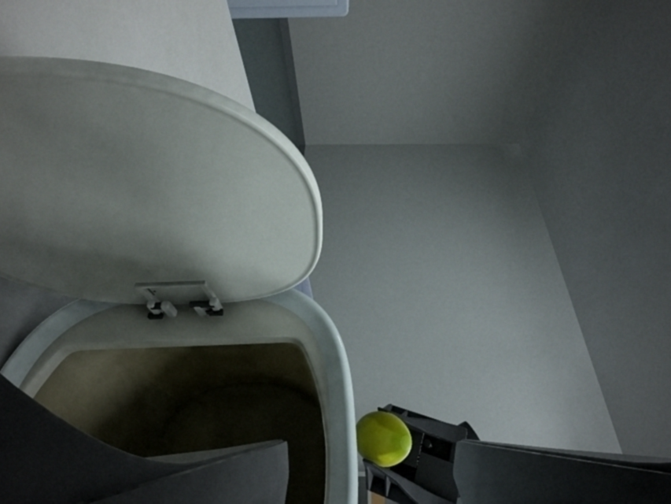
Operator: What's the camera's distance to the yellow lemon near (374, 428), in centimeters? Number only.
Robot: 39.3
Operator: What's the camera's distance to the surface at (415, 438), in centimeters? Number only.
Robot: 46.6
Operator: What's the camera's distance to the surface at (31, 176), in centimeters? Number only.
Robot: 8.7
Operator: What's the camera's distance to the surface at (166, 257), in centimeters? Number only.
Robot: 12.2
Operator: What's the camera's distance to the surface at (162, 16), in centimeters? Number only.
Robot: 24.9
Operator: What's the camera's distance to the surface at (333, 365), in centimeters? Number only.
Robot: 13.7
